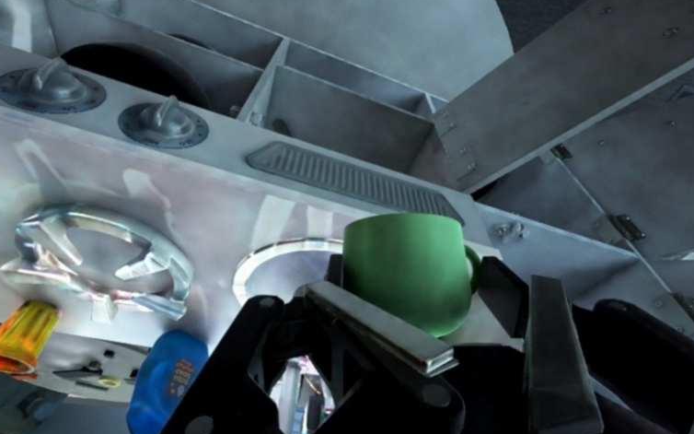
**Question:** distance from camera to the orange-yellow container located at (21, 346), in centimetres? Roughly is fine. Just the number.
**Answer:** 29

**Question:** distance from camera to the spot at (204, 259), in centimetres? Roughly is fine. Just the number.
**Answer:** 27

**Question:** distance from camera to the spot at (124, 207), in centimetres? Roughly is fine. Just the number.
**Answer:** 23

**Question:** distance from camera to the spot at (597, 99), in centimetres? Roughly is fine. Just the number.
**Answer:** 28

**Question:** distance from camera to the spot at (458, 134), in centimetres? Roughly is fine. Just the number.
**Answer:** 39

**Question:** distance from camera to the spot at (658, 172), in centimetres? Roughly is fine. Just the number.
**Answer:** 47

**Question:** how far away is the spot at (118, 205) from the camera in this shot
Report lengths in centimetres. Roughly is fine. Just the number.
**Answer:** 23

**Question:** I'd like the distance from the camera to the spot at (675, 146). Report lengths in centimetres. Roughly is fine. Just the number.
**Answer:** 49

